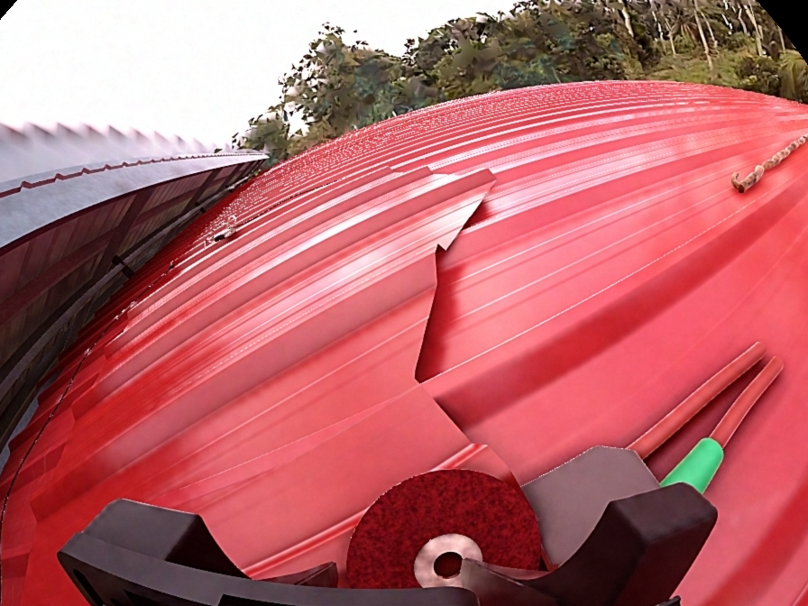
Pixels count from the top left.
fingers-to-point at <720, 288> vertical offset, gripper frame (inches) = up: 5.0
the point at <290, 427> from gripper fingertips (inches) = 7.2
Euclidean distance to the point at <511, 552> from fingertips (inches) = 2.6
the point at <720, 288> lateral offset from jaws (inches) = right: 14.0
